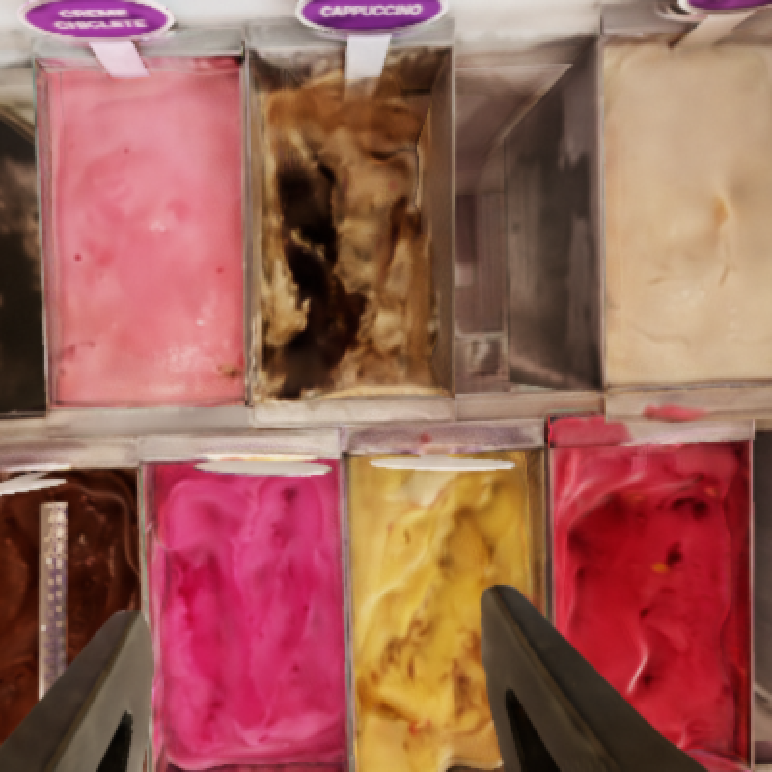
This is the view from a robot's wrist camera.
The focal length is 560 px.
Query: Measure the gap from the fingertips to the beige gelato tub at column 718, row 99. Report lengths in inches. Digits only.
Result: 14.5
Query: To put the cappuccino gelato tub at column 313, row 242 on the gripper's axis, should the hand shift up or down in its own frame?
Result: down
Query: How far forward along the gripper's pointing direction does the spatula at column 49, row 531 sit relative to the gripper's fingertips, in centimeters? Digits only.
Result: 19.6
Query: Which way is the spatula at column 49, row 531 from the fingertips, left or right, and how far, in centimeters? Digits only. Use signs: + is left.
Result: 15.6
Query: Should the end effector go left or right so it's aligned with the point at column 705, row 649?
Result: right
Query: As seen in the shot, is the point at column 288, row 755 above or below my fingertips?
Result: below
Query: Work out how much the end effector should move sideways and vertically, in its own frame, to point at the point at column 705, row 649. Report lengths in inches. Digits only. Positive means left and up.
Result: (-10.2, -9.6)
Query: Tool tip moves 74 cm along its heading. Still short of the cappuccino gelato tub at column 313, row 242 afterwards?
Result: no
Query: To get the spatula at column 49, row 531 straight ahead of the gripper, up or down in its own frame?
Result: down
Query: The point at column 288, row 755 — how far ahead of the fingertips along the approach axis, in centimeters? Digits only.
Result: 12.2
